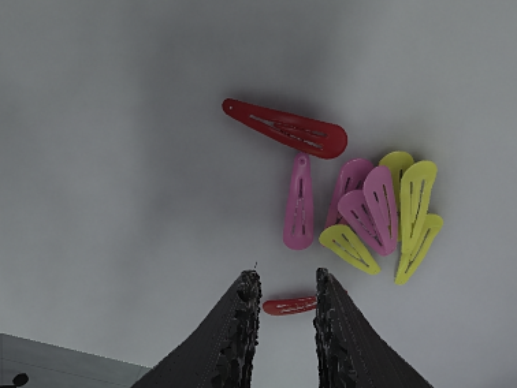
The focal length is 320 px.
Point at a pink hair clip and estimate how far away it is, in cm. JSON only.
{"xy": [297, 242], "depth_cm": 13.8}
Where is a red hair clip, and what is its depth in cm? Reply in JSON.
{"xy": [339, 141], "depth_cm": 11.2}
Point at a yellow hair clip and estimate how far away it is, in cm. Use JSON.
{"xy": [434, 224], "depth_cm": 13.2}
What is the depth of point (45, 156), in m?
0.118
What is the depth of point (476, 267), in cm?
15.3
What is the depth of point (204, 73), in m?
0.102
